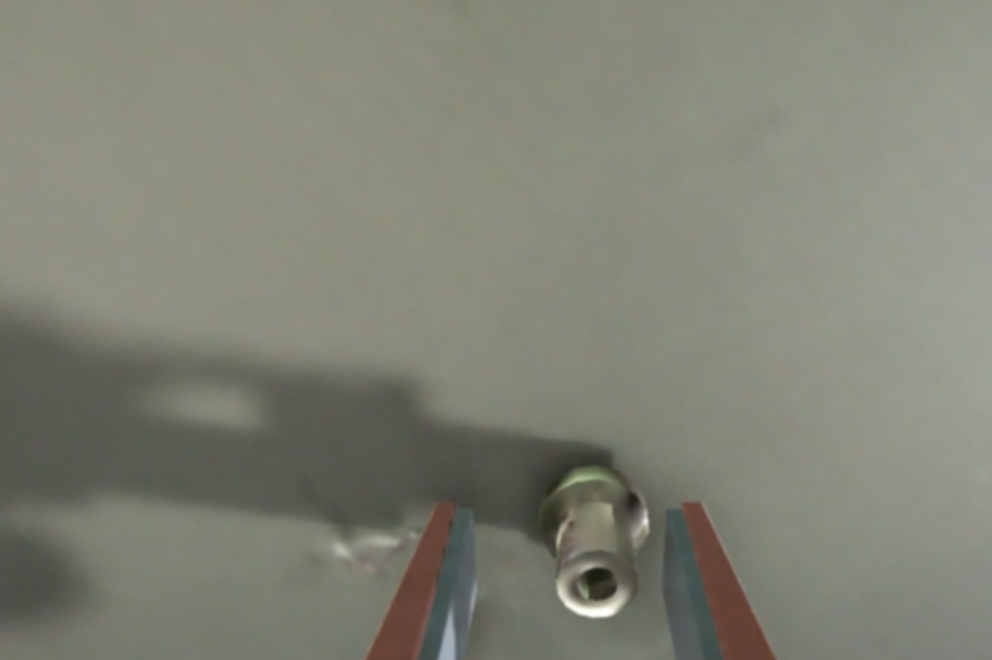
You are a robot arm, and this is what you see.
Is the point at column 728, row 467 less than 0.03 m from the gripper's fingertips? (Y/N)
N
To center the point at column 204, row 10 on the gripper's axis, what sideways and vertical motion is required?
0.064 m left, 0.099 m up
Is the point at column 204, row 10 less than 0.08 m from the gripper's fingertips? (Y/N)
N
